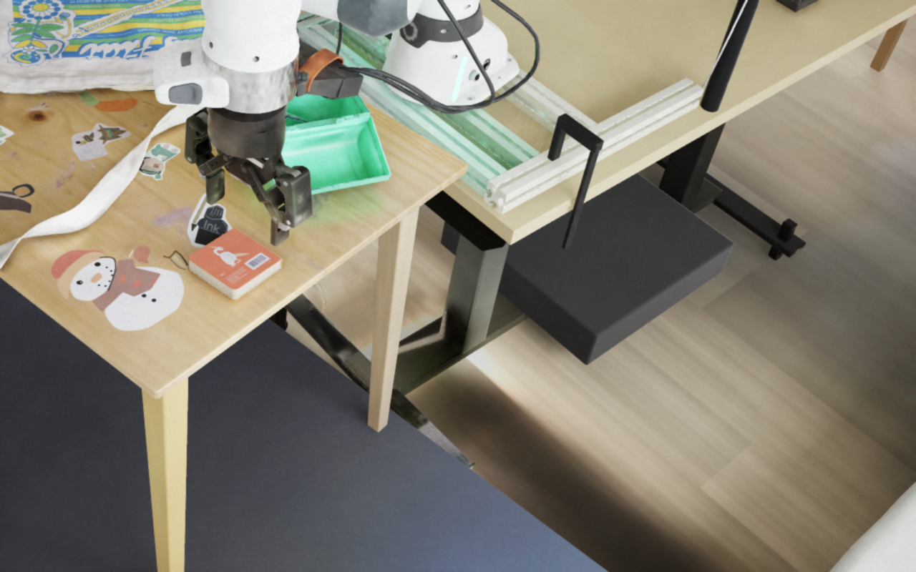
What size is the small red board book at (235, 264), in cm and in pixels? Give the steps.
Real size ≈ 7.1 cm
Endpoints: (206, 244), (261, 282)
Size in pixels = √((261 − 206)² + (282 − 244)²) = 67 px
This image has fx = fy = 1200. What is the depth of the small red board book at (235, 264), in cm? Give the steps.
Depth = focal length × real size ÷ size in pixels = 1200 × 7.1 ÷ 67 = 127.2 cm
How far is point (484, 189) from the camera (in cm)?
173.6
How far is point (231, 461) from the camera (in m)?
1.733
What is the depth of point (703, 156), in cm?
269.2
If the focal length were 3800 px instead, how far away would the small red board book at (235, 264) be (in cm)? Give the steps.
Depth = focal length × real size ÷ size in pixels = 3800 × 7.1 ÷ 67 = 402.7 cm
